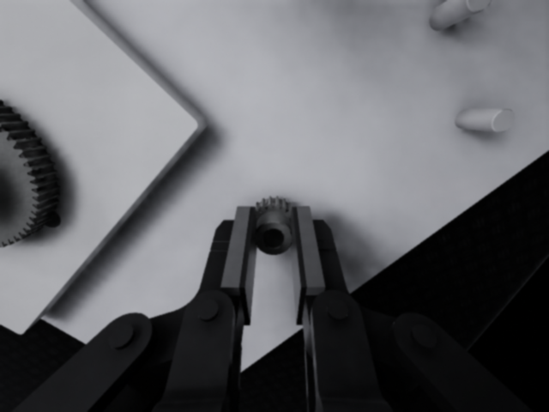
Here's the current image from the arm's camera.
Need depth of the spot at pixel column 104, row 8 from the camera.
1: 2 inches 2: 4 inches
2

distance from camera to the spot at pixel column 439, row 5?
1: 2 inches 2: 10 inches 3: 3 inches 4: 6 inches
3

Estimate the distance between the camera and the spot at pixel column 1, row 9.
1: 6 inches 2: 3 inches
2

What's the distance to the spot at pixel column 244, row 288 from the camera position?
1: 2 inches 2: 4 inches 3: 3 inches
3

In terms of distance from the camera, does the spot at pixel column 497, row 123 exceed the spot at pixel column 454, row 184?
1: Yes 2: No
2

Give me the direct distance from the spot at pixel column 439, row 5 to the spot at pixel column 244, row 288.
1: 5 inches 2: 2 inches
1

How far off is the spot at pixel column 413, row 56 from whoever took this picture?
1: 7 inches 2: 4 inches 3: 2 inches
2

